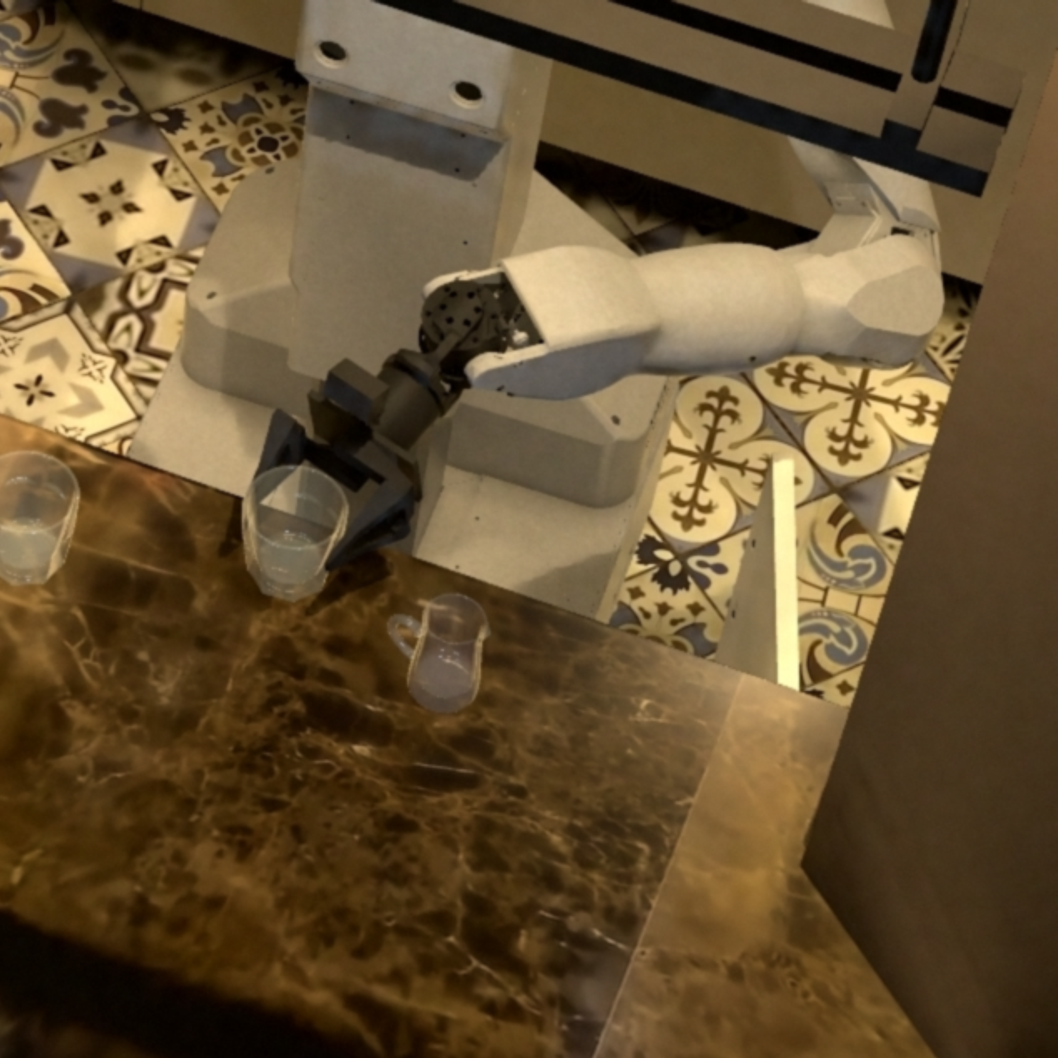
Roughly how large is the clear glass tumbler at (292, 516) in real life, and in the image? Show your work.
Real size ≈ 10.3 cm
Opposite edges: (270, 595), (307, 467)
Size in pixels = √((307 - 270)² + (595 - 467)²) = 133 px
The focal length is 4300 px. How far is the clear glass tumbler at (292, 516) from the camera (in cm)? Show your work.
Depth = focal length × real size / size in pixels = 4300 × 10.3 / 133 = 333.0 cm
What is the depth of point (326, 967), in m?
3.122
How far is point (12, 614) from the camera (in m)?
3.295
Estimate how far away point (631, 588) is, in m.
4.577
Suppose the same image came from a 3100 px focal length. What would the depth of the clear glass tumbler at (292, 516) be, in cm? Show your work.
Depth = focal length × real size / size in pixels = 3100 × 10.3 / 133 = 240.1 cm
